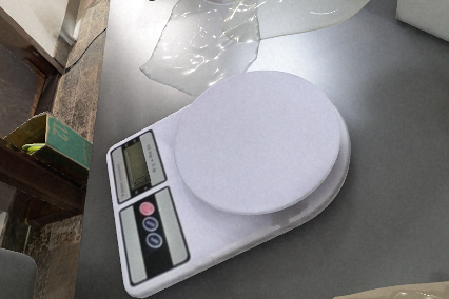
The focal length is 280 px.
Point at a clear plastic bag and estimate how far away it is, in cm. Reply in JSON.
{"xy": [303, 3], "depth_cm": 30.2}
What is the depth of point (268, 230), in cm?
21.0
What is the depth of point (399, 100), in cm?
24.7
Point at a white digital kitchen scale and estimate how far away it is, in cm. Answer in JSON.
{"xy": [293, 153], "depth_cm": 21.6}
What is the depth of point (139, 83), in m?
0.398
